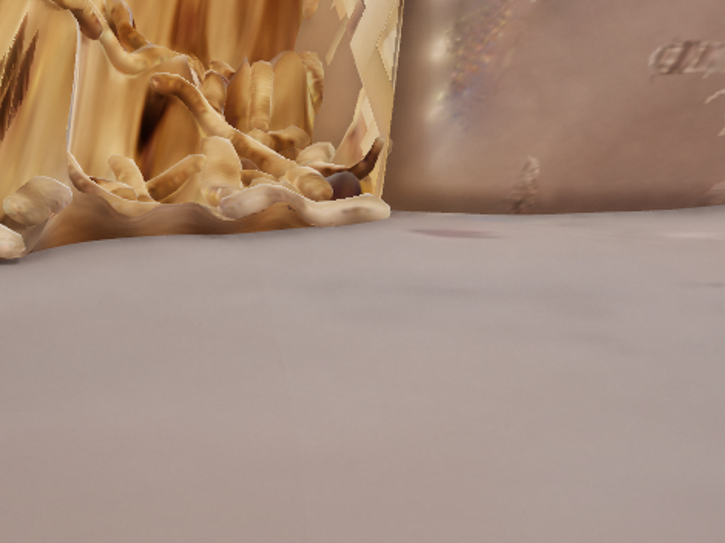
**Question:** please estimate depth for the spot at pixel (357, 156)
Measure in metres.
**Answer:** Around 1.32 metres.

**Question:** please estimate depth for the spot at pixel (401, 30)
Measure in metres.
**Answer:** Around 1.34 metres.

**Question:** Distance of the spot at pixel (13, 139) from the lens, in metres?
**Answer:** Around 1.26 metres.

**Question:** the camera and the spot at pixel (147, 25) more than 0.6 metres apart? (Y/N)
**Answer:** Y.

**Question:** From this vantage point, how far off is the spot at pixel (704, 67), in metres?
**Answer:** Around 1.27 metres.

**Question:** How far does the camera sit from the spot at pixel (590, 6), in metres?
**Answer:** Around 1.29 metres.

